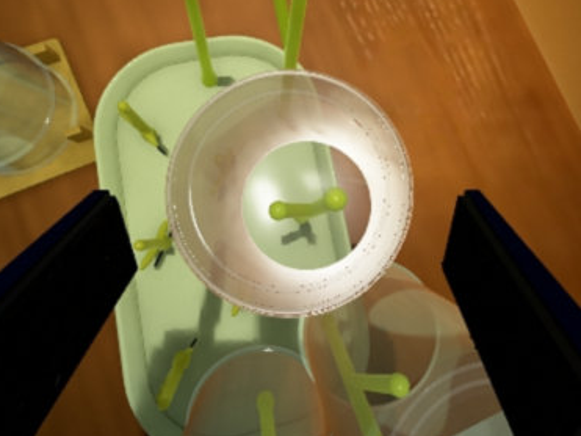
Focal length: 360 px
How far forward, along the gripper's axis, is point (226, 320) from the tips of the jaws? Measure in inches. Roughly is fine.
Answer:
4
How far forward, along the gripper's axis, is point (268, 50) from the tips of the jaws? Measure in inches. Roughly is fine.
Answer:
9
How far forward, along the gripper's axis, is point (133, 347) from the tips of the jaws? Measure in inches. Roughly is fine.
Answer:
3
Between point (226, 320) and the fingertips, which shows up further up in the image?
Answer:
the fingertips
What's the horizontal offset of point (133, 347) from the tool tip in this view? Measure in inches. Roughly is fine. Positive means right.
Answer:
-5
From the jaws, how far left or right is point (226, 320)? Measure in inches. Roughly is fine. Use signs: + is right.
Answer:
-2
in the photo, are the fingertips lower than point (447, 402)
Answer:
no
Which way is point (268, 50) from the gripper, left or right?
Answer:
left
